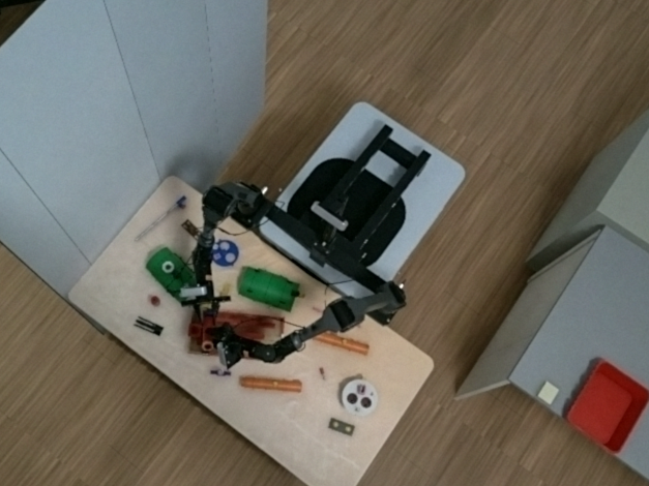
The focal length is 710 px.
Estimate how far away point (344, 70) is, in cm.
371.5
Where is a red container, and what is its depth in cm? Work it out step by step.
Pixel: (603, 422)
Edge pixels: (590, 438), (628, 375)
Apparent span = √((628 - 590)² + (438 - 375)²) = 74 px
Real span ≈ 26.1 cm
Distance = focal length × real span / apparent span = 710 × 26.1 / 74 = 250.4 cm
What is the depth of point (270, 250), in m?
2.63
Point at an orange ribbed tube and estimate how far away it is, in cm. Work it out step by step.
Pixel: (283, 387)
Edge pixels: (241, 382), (302, 387)
Apparent span = √((302 - 241)² + (387 - 382)²) = 61 px
Real span ≈ 20.7 cm
Distance = focal length × real span / apparent span = 710 × 20.7 / 61 = 240.9 cm
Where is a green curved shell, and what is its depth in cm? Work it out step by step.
Pixel: (283, 287)
Edge pixels: (242, 279), (295, 297)
Apparent span = √((295 - 242)² + (297 - 279)²) = 56 px
Real span ≈ 20.0 cm
Distance = focal length × real span / apparent span = 710 × 20.0 / 56 = 253.6 cm
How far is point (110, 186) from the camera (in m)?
2.32
